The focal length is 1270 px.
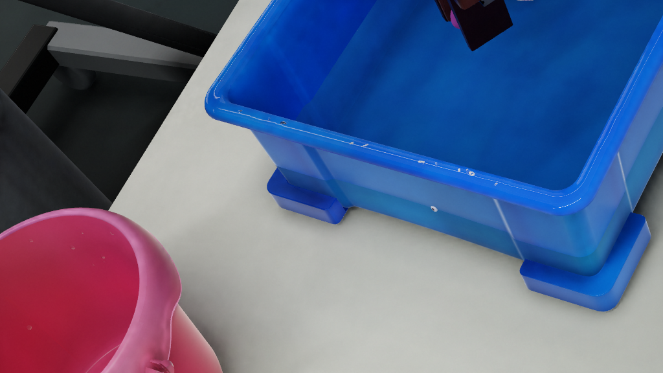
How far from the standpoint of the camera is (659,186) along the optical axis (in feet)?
1.857

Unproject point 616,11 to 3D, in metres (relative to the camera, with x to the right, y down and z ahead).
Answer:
(0.142, -0.087, 0.631)

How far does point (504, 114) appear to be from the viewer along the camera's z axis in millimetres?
621

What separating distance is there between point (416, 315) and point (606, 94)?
141 mm

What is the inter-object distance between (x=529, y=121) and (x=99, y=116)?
1.318m

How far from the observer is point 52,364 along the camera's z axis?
61.1 cm

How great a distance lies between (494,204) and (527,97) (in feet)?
0.364

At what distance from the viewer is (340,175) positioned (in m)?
0.590

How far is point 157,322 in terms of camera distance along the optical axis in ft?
1.673

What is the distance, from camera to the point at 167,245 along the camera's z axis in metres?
0.658

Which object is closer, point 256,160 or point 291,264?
point 291,264

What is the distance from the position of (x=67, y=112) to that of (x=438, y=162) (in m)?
1.447

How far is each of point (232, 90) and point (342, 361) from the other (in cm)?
13.4

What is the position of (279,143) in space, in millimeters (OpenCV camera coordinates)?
(-24, -20, 590)

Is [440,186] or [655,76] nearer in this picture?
[655,76]

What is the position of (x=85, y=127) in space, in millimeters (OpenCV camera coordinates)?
(-359, -87, 1851)

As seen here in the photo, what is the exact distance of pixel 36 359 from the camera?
60.3 cm

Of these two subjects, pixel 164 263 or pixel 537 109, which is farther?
pixel 537 109

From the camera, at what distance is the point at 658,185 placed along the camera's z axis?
0.566 meters

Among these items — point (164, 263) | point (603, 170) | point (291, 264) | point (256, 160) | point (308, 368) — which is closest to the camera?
point (603, 170)

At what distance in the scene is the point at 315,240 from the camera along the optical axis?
622 millimetres

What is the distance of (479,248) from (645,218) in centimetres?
8.0

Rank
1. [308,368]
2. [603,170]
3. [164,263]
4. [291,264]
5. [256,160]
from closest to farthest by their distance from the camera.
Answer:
1. [603,170]
2. [164,263]
3. [308,368]
4. [291,264]
5. [256,160]
